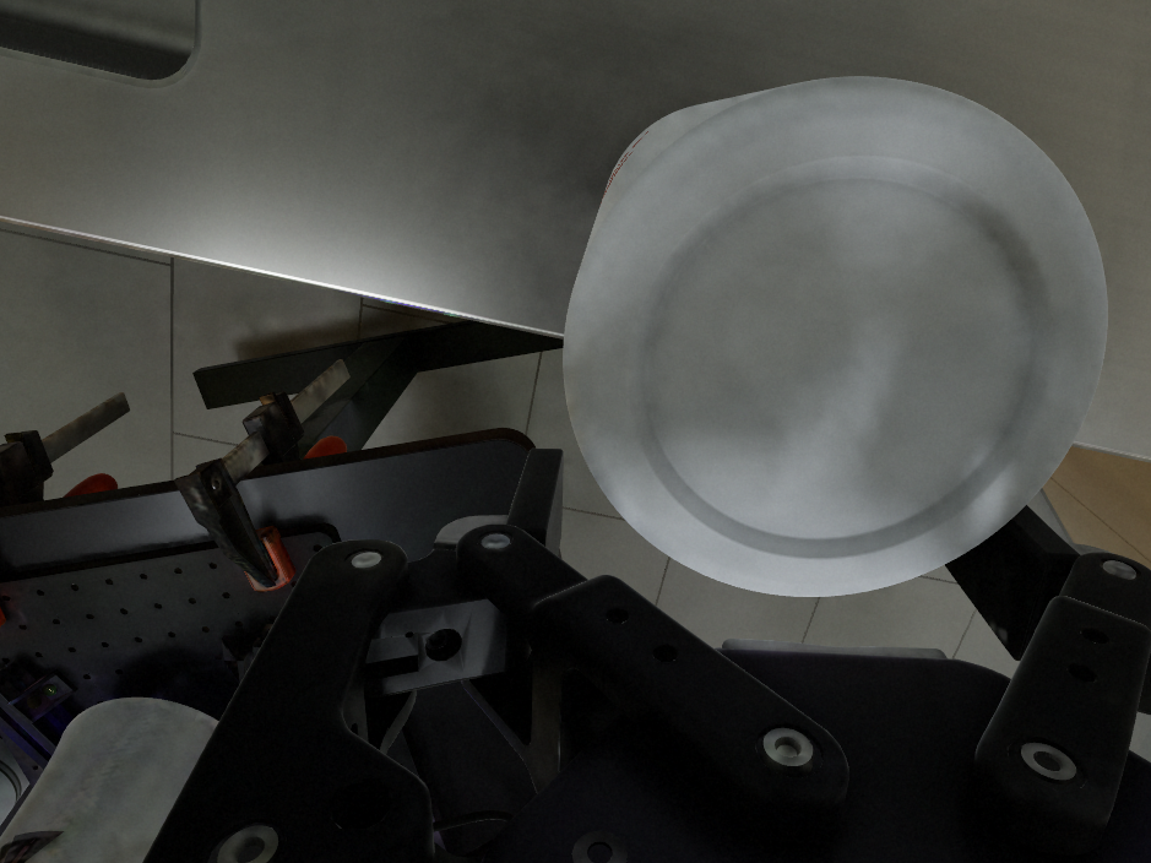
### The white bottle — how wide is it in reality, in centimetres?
8.6cm

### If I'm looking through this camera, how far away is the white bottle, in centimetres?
12.1cm

